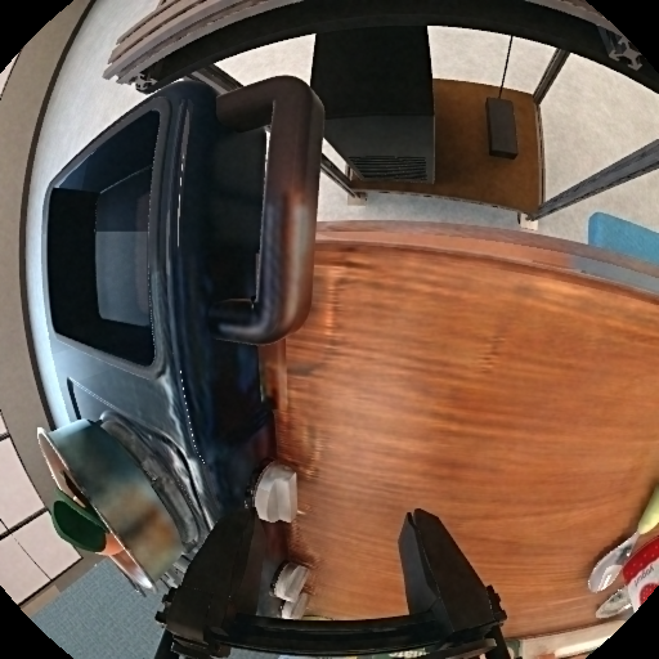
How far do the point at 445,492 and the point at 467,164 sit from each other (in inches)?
24.26

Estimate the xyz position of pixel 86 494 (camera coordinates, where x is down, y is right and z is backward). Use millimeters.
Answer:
(58, -85, -63)

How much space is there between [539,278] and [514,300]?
0.012m

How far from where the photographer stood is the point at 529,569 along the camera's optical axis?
0.096 m

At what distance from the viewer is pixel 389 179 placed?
0.537 m

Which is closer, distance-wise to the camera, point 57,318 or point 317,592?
point 57,318

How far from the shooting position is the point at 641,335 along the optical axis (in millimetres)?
64

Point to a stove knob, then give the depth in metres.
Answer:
[279, 479], 0.106 metres

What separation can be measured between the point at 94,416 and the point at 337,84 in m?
0.419

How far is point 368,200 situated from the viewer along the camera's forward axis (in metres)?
0.738

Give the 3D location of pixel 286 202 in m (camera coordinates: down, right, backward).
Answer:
(-0.032, -0.011, -0.068)

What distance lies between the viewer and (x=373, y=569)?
13.1 centimetres

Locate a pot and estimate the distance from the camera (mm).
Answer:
[115,480], 78 mm

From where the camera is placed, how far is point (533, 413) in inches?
3.41

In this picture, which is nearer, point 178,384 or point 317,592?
point 178,384

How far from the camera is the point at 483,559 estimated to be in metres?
0.105

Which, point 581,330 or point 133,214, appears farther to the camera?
point 133,214

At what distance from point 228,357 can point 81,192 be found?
16.6 centimetres

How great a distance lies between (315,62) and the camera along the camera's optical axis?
0.269m
